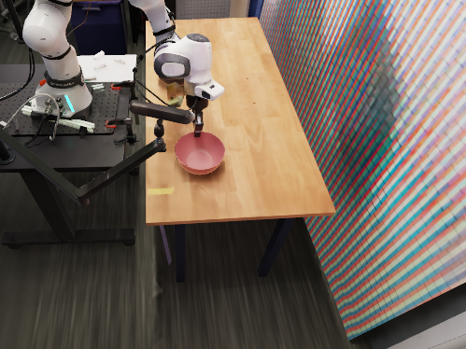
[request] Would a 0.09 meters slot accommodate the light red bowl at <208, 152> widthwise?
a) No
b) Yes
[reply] a) No
